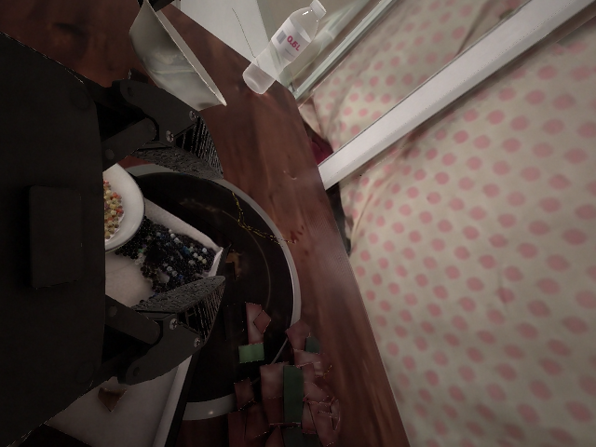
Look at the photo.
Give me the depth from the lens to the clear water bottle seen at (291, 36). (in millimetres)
about 592 mm
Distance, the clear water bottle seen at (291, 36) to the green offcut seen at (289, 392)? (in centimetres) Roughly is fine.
about 64 cm
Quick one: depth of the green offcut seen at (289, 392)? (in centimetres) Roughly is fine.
about 33 cm
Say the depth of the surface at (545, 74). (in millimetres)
about 497 mm
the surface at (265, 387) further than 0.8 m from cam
no
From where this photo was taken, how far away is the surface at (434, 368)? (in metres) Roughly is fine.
about 0.56 m
